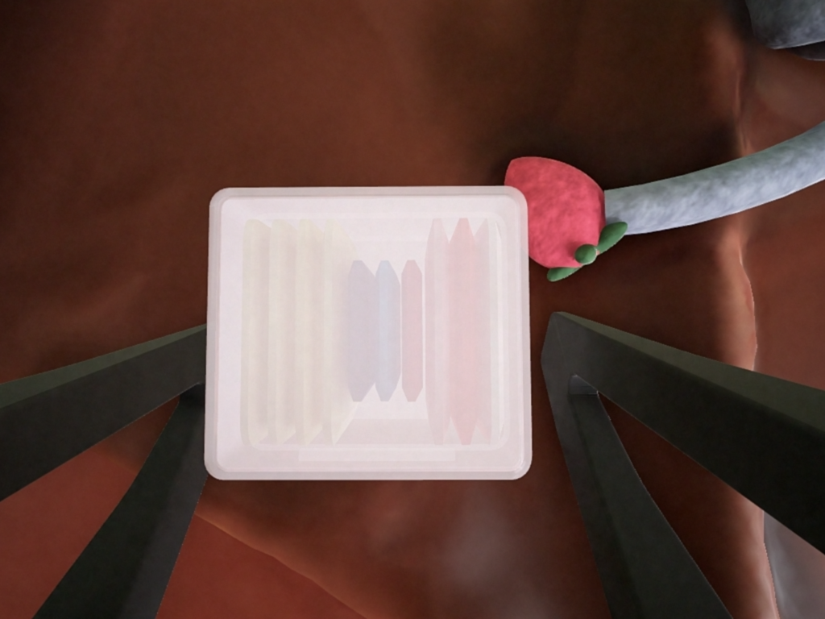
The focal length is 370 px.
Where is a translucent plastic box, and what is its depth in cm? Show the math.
Position in the image: (387, 365)
Edges: (207, 332), (529, 332)
Size in pixels = 529 − 207 = 322 px
Real size ≈ 5.3 cm
Depth = focal length × real size ÷ size in pixels = 370 × 5.3 ÷ 322 = 6.1 cm
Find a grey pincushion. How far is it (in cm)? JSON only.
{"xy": [555, 241], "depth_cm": 8.3}
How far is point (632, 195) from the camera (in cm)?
8.0
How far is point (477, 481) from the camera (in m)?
0.094
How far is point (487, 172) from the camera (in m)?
0.099
